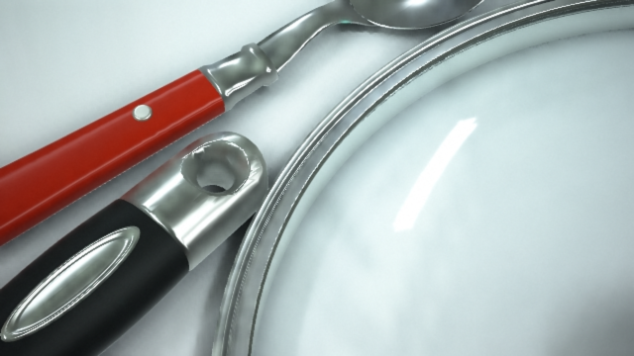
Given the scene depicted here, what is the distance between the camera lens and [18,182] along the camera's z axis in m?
0.421

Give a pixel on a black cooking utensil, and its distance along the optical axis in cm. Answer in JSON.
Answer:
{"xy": [93, 309], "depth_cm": 39.0}

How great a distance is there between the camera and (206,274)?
42.0cm

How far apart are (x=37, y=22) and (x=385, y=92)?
0.324ft

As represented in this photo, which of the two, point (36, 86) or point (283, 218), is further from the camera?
point (36, 86)

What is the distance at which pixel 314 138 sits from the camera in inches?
16.89

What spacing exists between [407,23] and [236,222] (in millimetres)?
80

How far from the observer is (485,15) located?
17.77 inches

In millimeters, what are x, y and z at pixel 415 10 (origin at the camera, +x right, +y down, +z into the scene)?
(27, -46, 462)

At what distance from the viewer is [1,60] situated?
1.484 feet

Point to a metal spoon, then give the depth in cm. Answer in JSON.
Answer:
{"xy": [238, 76], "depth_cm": 44.0}

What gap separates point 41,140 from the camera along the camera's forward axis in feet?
1.442

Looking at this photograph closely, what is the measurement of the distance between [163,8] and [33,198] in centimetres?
7.4

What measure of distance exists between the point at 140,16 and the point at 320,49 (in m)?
0.050

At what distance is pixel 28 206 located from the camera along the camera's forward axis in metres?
0.418

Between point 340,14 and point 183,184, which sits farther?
point 340,14

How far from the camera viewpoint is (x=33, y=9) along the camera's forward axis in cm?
46.2

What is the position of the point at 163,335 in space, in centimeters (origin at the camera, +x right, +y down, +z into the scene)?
(-3.7, 3.8, 41.1)

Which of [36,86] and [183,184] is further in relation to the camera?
[36,86]
